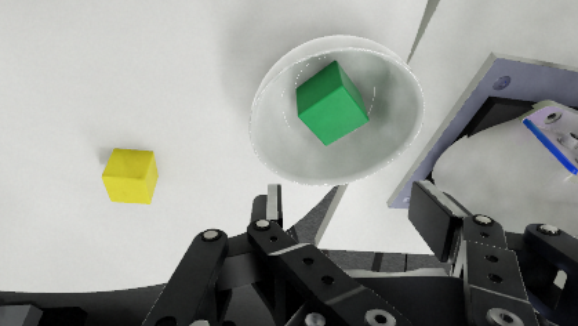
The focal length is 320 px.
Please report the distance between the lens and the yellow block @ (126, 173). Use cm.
The camera is 36 cm from the yellow block @ (126, 173).
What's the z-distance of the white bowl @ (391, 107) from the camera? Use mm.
About 326 mm.
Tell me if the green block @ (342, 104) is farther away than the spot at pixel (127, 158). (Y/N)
N
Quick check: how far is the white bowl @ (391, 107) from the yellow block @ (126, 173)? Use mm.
About 304 mm apart.
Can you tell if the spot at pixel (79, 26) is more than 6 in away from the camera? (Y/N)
Y
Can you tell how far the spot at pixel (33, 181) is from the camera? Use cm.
Estimated at 42 cm.
